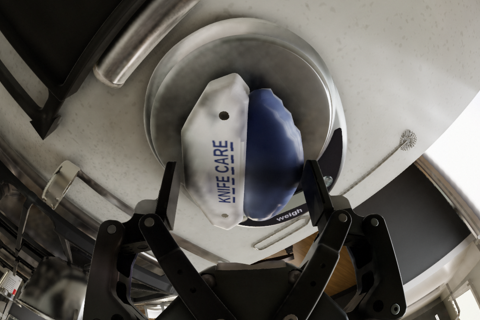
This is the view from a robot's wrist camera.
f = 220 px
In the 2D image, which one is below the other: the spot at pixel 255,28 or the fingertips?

The fingertips.

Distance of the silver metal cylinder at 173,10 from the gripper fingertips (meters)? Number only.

0.105

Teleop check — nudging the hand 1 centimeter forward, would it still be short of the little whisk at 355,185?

Yes.

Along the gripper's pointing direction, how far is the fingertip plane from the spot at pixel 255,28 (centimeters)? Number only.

3.7

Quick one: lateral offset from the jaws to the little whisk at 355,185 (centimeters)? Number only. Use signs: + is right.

13.8

